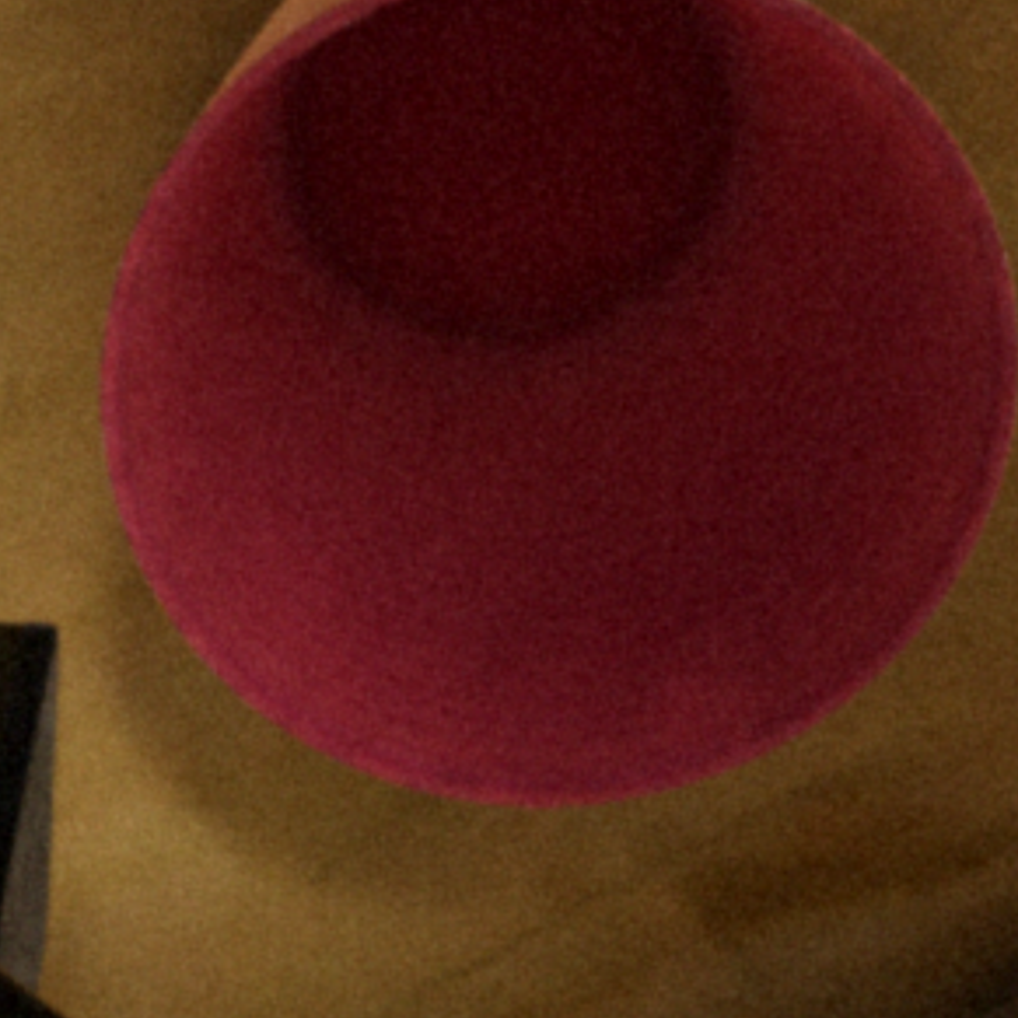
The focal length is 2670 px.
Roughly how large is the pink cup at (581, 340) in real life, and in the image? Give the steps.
Actual size ≈ 7.8 cm
Edges: (311, 746), (808, 1)
Apparent size = sqrt((808 - 311)^2 + (746 - 1)^2) = 896 px
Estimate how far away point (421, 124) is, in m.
0.29
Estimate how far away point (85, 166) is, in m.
0.30
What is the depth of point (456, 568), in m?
0.27
